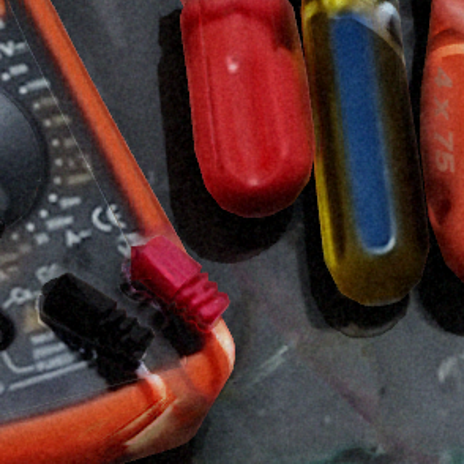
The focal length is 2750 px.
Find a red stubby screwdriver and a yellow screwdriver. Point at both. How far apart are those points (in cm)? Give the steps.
Red stubby screwdriver: at (258, 71), depth ~ 65.0 cm
Yellow screwdriver: at (368, 229), depth ~ 64.3 cm
Gap in the image plane ~ 4.6 cm
Depth gap = 65.0 - 64.3 = 0.7 cm
Total distance = sqrt(gap in the image plane**2 + depth gap**2) = sqrt(4.6**2 + 0.7**2) = 4.7 cm
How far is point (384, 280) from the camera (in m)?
0.64
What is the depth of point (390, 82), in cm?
66.2
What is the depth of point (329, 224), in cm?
64.9
